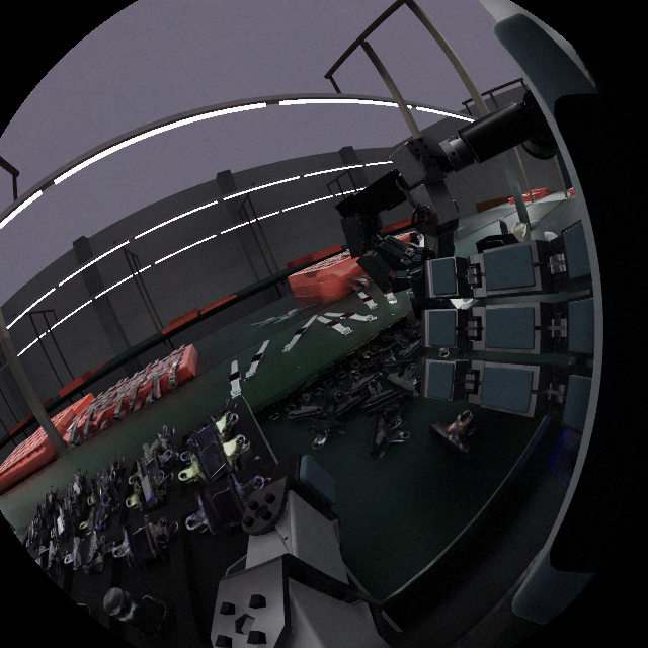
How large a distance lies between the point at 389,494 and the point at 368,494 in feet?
0.07

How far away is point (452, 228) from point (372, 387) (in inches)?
8.50

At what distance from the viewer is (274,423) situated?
362mm

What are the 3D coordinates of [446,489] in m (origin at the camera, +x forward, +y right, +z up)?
(0.170, 0.103, -0.140)

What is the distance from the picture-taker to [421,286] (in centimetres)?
28.8

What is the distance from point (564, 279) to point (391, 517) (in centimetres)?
20.9

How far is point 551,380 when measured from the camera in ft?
0.30

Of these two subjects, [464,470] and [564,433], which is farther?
[564,433]

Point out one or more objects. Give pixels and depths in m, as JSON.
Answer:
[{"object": "red-orange holder", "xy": [173, 383], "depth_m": 0.668}, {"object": "clamped watch case", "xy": [234, 504], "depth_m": 0.188}]

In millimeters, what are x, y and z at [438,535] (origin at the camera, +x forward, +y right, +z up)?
(134, 87, -159)

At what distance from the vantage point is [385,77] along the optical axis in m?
0.94

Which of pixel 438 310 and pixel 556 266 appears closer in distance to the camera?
pixel 556 266

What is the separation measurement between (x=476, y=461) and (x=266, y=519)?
0.670 feet

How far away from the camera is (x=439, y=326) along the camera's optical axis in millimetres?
148

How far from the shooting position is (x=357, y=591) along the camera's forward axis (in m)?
0.05

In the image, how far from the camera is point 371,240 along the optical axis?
347mm

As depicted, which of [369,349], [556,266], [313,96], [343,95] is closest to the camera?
[556,266]

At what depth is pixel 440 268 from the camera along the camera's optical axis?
145 mm
